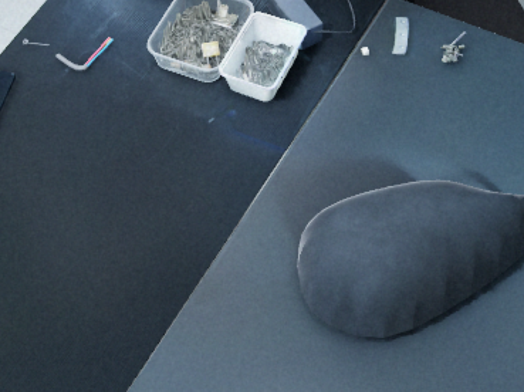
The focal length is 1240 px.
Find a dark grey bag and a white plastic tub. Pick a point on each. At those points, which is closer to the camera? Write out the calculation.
Dark grey bag: at (436, 256), depth ≈ 191.7 cm
White plastic tub: at (264, 30), depth ≈ 237.4 cm
Comparison: 191.7 < 237.4
Closer: dark grey bag
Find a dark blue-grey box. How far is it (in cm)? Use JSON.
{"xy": [279, 2], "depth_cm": 238.8}
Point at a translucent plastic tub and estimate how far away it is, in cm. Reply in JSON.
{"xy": [230, 0], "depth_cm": 241.2}
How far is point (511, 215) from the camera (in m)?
1.963
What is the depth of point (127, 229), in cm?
215.9
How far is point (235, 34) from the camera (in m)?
2.397
